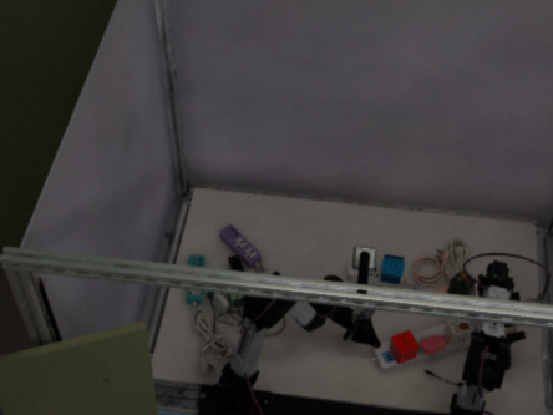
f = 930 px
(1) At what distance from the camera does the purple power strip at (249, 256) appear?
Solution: 2.81 meters
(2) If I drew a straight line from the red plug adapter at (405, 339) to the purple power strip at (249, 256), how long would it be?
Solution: 0.55 meters
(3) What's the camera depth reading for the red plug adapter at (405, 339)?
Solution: 2.56 meters
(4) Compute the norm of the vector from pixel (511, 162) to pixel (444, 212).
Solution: 0.30 meters
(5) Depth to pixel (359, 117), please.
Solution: 2.76 meters
